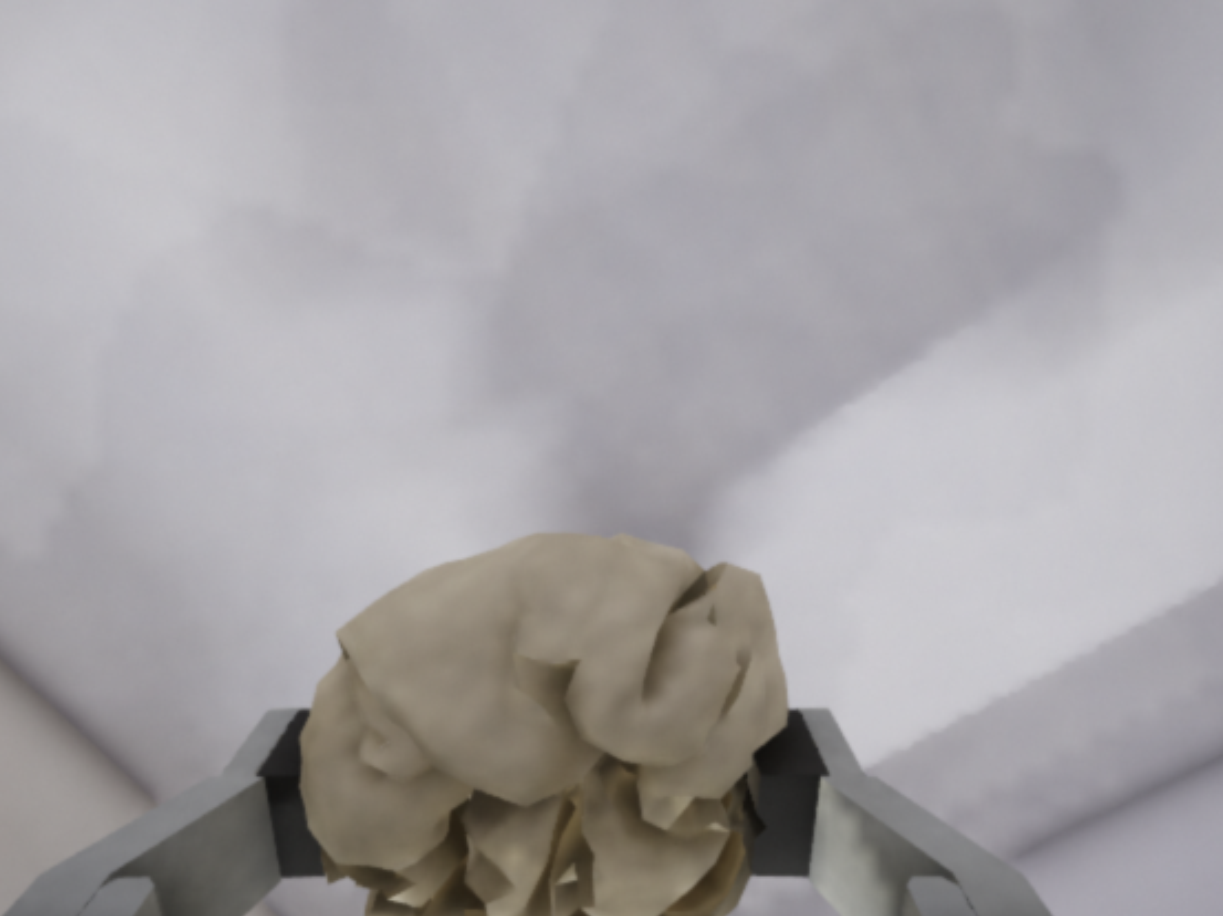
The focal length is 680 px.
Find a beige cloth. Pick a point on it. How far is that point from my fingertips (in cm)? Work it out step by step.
Where the fingertips would meet: at (551, 738), depth: about 11.3 cm
Beige cloth: at (498, 784), depth: about 8.1 cm
Forward = object depth - fingertip depth = 8.1 - 11.3 = -3.2 cm
Right of the fingertips: about -0.4 cm
Down from the fingertips: about -0.7 cm
Distance = sqrt(forward^2 + right^2 + down^2) = sqrt((-3.2)^2 + (-0.4)^2 + (-0.7)^2) = 3.3 cm
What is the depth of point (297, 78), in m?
0.14
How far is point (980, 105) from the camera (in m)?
0.14
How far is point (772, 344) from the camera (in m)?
0.15
